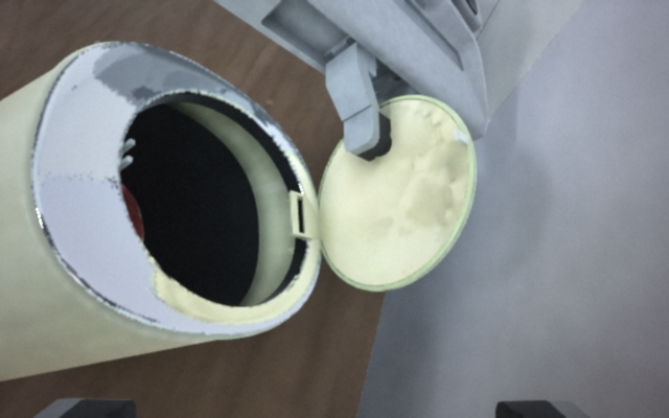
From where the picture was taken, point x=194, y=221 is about 0.221 m away.
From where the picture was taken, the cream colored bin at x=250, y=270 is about 0.197 m away.
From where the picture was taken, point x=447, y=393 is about 0.266 m away.
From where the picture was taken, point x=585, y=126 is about 0.206 m away.
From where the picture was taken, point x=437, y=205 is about 0.150 m away.
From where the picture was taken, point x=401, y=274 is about 0.154 m away.
